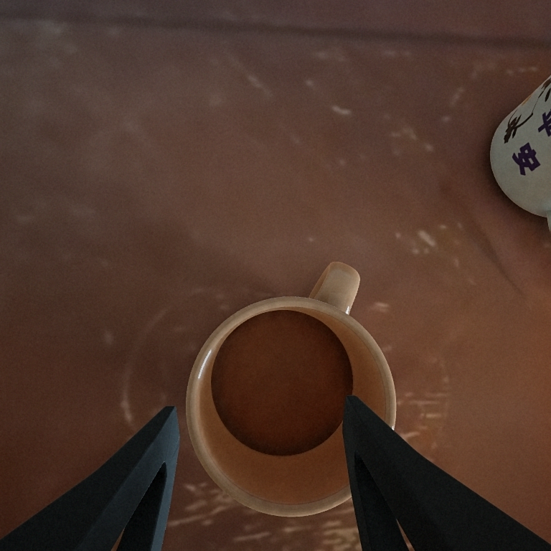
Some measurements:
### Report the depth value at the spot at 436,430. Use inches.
9.5 in.

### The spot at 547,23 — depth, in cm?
29.9 cm.

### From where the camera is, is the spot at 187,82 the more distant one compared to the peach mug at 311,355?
Yes.

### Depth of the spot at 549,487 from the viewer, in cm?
23.8 cm.

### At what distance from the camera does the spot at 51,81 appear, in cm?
27.9 cm.

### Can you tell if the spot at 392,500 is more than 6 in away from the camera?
No.

